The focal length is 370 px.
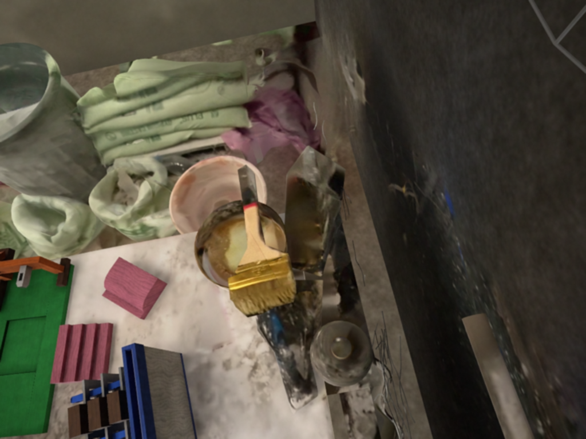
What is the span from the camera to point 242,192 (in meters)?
0.617

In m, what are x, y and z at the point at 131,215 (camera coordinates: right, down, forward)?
(-0.595, -0.016, 1.354)

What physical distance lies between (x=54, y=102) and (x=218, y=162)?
2.386ft

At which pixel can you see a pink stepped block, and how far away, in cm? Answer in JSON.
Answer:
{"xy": [71, 366], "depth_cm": 59.6}

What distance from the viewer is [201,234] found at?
0.616 m

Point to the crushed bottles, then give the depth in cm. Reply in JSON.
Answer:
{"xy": [305, 204], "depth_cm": 64.7}

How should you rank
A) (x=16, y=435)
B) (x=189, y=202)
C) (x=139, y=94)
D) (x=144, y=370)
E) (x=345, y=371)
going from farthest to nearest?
1. (x=139, y=94)
2. (x=189, y=202)
3. (x=16, y=435)
4. (x=144, y=370)
5. (x=345, y=371)

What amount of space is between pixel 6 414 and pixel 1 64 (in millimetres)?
1432

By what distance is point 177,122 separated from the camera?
1.435m

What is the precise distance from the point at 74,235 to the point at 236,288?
1235mm

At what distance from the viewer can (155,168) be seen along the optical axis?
4.997 ft

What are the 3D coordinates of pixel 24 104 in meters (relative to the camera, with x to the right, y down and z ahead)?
(-1.171, -0.503, 1.607)

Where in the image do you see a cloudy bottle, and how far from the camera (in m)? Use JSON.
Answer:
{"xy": [337, 358], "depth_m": 0.425}

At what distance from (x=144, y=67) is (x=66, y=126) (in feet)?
1.227

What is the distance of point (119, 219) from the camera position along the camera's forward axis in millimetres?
1348

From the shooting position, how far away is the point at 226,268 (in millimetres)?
626

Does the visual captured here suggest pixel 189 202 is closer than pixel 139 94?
Yes

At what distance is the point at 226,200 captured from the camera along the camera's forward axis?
1.118 m

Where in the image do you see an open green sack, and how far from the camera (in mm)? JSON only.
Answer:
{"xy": [66, 222], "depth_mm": 1462}

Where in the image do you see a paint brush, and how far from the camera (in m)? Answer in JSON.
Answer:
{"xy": [259, 290], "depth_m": 0.541}

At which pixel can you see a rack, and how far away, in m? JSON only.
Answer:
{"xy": [158, 404], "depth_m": 0.481}

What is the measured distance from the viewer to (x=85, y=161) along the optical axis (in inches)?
59.12

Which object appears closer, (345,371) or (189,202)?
(345,371)
